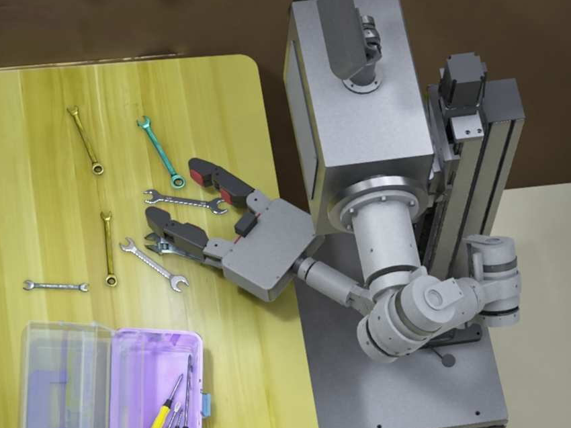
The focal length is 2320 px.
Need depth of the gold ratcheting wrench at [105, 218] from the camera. about 4.35 m
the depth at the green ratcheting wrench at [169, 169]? about 4.40 m
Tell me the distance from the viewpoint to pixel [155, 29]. about 4.47 m
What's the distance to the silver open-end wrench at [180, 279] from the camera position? about 4.30 m
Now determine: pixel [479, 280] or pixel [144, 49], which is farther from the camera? pixel [144, 49]
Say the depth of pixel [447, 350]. about 4.63 m
